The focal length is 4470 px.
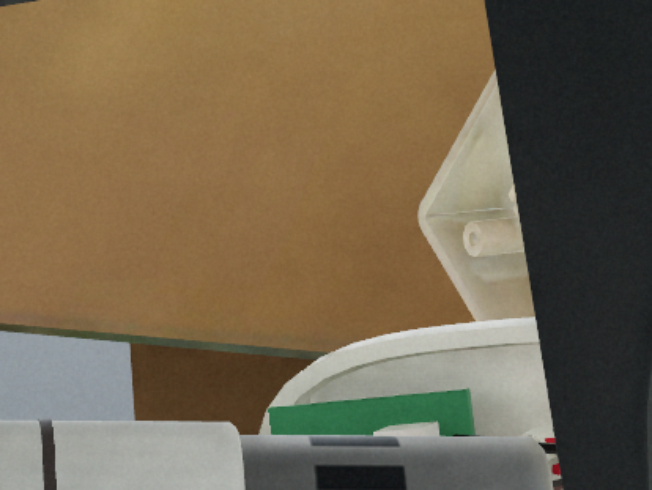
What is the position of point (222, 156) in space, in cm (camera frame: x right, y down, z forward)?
(-2.7, -2.3, 118.8)

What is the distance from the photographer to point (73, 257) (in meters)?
1.216

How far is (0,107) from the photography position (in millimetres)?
1288

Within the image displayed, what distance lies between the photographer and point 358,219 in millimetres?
1126

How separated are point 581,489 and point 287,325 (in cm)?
74.2

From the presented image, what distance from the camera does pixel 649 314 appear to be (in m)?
0.375

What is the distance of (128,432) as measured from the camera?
0.448m

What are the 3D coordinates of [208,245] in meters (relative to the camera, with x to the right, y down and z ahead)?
(-0.031, 0.000, 1.170)

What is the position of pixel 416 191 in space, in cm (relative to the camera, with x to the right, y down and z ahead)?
(2.3, -1.3, 111.4)

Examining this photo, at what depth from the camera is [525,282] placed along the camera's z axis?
65.2 centimetres

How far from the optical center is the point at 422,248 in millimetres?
1099

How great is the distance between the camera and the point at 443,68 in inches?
44.67

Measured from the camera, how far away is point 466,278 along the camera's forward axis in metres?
0.649
